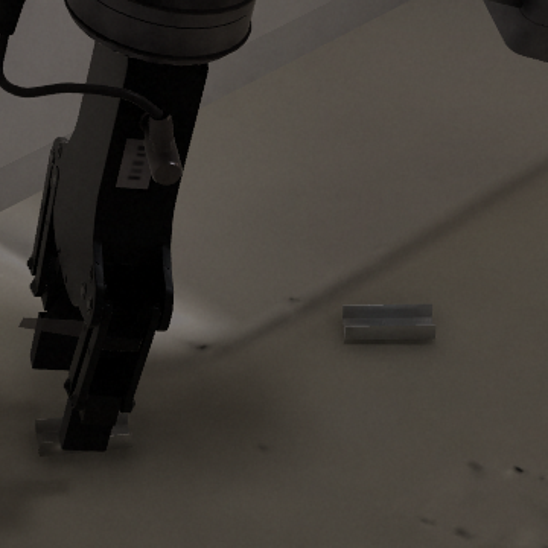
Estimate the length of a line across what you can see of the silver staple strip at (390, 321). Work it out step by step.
Actual span ≈ 3.2 cm
Edges: (342, 321), (431, 321)
Span in the image = 431 − 342 = 89 px
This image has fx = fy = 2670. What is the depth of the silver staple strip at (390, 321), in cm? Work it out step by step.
Distance from the camera = focal length × actual span ÷ span in the image = 2670 × 3.2 ÷ 89 = 96.0 cm
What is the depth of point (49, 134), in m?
1.01
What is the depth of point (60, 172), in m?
0.87
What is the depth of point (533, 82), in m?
1.07
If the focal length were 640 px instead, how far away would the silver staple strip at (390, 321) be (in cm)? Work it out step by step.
Distance from the camera = focal length × actual span ÷ span in the image = 640 × 3.2 ÷ 89 = 23.0 cm
